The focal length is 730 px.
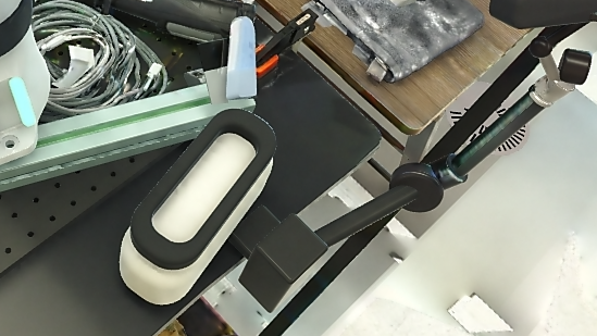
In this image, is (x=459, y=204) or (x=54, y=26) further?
(x=459, y=204)

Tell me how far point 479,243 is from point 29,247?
1190 millimetres

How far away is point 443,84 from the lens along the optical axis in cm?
91.0

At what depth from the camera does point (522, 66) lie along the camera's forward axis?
1133 mm

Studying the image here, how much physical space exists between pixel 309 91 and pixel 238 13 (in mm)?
127

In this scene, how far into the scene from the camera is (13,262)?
657mm

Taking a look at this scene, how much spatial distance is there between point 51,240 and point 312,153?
29.2cm

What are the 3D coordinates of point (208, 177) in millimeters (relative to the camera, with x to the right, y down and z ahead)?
(-81, 9, 655)

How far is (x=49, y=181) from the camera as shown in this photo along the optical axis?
2.306 ft

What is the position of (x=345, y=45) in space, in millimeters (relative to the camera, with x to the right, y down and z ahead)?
(57, -151, 903)

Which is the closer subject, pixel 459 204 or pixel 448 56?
pixel 448 56

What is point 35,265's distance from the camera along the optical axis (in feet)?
2.230

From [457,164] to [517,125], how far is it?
78 millimetres

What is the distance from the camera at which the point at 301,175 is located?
0.796 meters

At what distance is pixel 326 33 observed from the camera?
90.5cm

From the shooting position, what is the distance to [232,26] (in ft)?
2.206

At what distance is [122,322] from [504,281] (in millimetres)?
1134

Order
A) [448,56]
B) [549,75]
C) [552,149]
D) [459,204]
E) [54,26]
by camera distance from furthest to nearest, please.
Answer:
1. [552,149]
2. [459,204]
3. [448,56]
4. [54,26]
5. [549,75]

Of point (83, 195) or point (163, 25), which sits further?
point (163, 25)

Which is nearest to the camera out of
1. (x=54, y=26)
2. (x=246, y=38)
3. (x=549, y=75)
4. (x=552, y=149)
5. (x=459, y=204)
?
(x=549, y=75)

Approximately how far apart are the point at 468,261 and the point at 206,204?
3.611 feet

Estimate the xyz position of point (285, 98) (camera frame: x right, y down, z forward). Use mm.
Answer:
(-15, -80, 837)

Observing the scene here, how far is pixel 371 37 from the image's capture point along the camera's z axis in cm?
89.6
